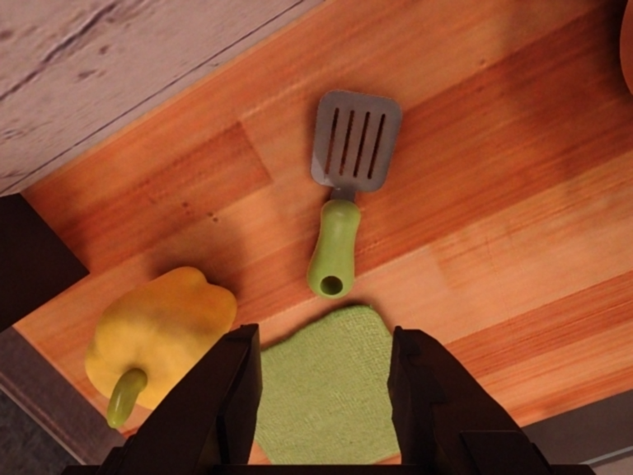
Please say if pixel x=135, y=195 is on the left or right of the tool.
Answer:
left
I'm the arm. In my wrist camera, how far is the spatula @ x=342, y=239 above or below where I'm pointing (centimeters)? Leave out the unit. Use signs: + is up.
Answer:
+2.2
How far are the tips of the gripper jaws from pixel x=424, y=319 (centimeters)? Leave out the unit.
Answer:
8.7
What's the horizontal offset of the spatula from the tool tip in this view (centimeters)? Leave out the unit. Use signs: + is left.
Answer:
-0.8
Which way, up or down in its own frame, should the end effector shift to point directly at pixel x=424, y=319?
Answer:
down
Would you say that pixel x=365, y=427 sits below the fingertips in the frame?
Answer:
yes
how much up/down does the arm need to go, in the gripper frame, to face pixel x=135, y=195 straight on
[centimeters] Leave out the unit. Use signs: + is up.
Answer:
+3.8
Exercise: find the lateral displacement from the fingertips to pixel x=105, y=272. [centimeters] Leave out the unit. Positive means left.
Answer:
+10.8
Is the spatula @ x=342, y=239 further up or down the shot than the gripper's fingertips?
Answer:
up
